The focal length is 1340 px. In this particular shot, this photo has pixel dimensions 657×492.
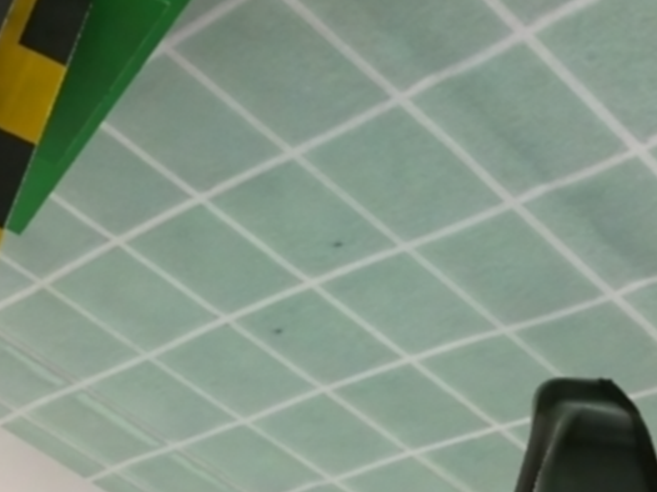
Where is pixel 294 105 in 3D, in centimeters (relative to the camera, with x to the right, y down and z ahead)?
(-0.9, -3.6, 34.9)

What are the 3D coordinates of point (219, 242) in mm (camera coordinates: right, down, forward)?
(-33, -1, 406)

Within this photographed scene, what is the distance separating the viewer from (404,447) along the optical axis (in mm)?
484

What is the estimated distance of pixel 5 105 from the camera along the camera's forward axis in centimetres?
14.2

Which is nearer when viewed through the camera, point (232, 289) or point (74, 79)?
point (74, 79)

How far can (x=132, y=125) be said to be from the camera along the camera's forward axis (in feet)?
1.212

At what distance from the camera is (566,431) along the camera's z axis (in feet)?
0.322

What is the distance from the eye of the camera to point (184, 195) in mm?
391

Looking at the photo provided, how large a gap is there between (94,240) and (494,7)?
162 millimetres

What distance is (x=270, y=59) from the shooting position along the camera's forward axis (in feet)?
1.105

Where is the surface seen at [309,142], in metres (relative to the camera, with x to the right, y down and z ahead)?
(-0.005, -0.028, 0.360)

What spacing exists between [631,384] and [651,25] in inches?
5.85

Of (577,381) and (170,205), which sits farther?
(170,205)

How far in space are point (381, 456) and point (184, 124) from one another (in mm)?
178

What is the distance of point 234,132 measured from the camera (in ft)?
1.190

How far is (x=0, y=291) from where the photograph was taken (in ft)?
1.464

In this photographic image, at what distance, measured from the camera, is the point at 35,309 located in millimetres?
451

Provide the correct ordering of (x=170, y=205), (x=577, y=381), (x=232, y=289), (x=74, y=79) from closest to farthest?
(x=577, y=381)
(x=74, y=79)
(x=170, y=205)
(x=232, y=289)

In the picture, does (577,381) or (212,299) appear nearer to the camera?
(577,381)

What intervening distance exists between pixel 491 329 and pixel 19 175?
0.290 m

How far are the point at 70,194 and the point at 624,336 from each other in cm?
17.1

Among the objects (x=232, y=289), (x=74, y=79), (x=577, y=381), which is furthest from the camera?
(x=232, y=289)

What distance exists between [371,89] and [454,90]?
0.069 ft
